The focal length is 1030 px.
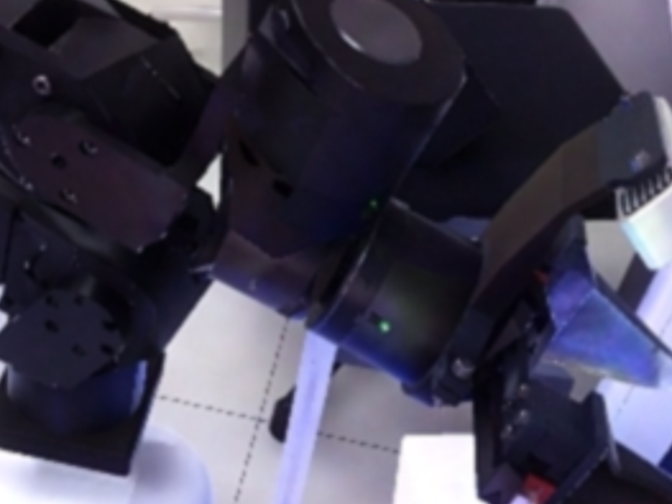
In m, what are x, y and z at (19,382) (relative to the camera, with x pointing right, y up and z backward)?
(-0.136, -0.056, -0.439)

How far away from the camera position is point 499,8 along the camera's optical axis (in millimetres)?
1561

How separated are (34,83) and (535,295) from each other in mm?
183

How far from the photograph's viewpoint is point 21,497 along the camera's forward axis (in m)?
0.475

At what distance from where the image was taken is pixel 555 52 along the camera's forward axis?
148.9cm

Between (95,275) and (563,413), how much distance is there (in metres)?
0.175

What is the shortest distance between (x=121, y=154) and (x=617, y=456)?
18.5 centimetres

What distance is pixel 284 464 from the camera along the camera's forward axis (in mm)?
1072

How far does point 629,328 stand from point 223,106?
199 mm

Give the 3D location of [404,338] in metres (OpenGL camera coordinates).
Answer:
(0.024, -0.030, -0.351)

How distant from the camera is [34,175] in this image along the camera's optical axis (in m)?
0.349

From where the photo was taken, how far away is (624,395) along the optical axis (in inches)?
35.55

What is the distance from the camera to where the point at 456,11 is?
1533 mm

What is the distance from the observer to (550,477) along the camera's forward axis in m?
0.310

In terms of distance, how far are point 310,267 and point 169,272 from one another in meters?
0.069

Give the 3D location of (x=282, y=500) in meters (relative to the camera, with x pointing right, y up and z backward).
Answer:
(-0.059, -0.272, -1.114)

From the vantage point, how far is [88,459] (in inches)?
17.77
